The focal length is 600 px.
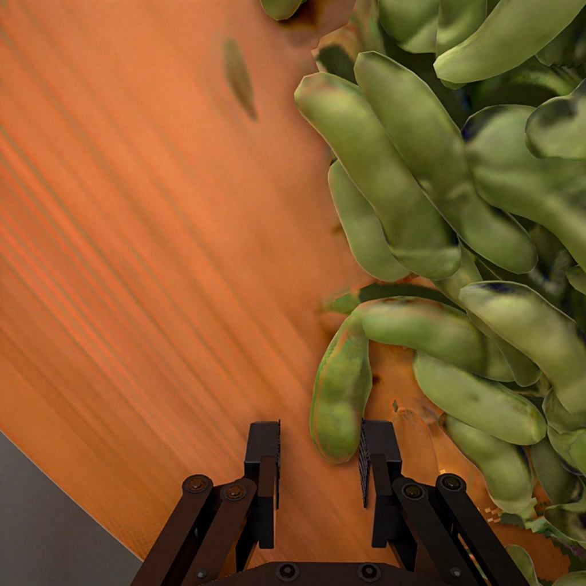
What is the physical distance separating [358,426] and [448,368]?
3.1cm

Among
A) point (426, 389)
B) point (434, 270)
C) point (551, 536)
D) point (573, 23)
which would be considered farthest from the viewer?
point (551, 536)

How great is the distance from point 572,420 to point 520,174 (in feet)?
0.217

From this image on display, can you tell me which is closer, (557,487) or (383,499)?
(383,499)

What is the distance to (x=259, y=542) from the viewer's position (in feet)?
0.499

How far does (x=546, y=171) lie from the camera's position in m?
0.115

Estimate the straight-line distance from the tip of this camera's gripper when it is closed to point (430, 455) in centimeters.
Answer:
3.5

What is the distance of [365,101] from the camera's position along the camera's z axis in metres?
0.123

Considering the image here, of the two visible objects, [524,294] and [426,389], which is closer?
[524,294]

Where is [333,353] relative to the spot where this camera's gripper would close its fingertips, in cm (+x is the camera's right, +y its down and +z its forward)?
(0.3, -2.6, -1.8)

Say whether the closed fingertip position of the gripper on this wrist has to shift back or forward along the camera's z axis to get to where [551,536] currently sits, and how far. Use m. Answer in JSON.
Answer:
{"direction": "forward", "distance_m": 0.020}

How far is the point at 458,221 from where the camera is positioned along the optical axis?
125mm

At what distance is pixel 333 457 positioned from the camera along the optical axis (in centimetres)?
17.6

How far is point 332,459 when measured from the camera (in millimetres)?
177

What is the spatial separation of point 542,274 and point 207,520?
10.0 centimetres

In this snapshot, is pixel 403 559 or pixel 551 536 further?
pixel 551 536

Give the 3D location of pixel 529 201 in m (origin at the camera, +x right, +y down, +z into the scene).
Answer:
(0.046, -0.018, 0.117)

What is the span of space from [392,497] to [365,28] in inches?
4.32

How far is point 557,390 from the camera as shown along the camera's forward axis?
0.459 feet

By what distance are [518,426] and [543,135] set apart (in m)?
0.085

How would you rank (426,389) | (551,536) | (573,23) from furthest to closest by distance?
(551,536), (426,389), (573,23)

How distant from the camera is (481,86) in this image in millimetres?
128

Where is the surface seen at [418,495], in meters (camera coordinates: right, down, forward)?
(0.030, 0.048, 0.143)

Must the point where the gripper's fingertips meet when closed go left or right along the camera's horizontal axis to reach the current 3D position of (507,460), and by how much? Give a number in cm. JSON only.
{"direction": "right", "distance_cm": 5.4}

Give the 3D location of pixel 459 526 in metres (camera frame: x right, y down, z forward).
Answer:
(0.038, 0.053, 0.137)

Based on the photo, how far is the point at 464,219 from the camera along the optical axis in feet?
0.408

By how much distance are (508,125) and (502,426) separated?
0.081 m
